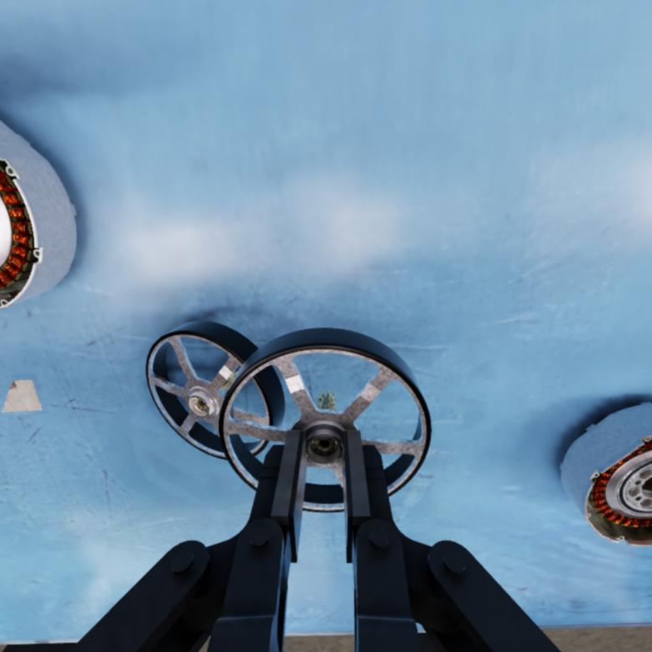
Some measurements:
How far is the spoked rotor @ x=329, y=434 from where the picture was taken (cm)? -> That's 13.0 cm.
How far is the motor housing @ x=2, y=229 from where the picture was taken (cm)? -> That's 15.7 cm.
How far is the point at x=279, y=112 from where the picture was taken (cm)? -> That's 15.8 cm.
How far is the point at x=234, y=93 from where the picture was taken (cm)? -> That's 15.6 cm.
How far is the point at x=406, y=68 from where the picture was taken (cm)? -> That's 14.9 cm.
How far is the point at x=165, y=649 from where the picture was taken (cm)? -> That's 8.7 cm.
